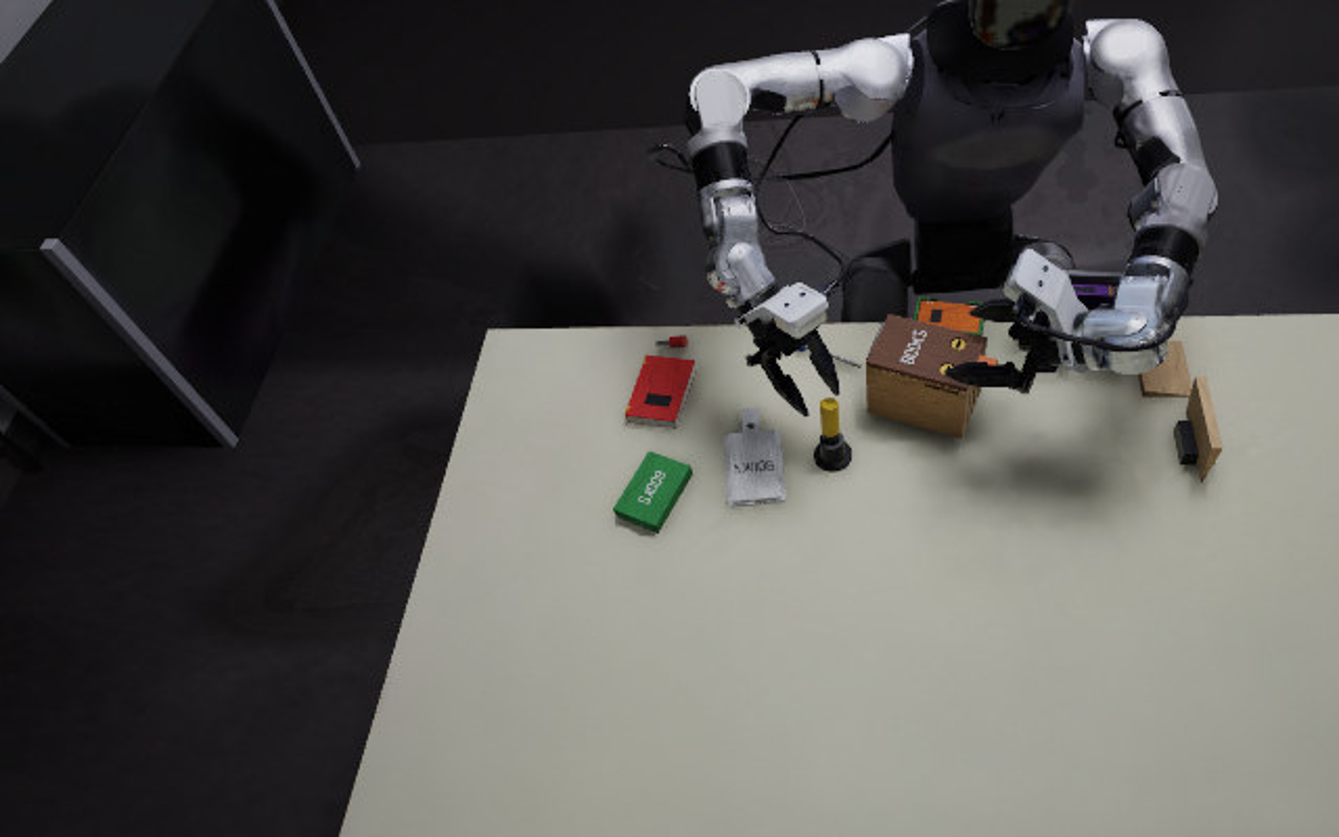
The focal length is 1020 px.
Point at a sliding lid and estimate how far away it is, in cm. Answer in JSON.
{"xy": [750, 486], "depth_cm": 116.8}
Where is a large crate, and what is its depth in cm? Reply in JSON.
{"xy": [904, 358], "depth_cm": 112.8}
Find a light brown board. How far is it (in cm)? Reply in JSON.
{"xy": [1206, 438], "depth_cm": 104.8}
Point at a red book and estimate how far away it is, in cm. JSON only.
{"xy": [674, 375], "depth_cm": 127.5}
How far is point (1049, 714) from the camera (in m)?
0.972
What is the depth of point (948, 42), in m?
1.109
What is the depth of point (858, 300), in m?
1.462
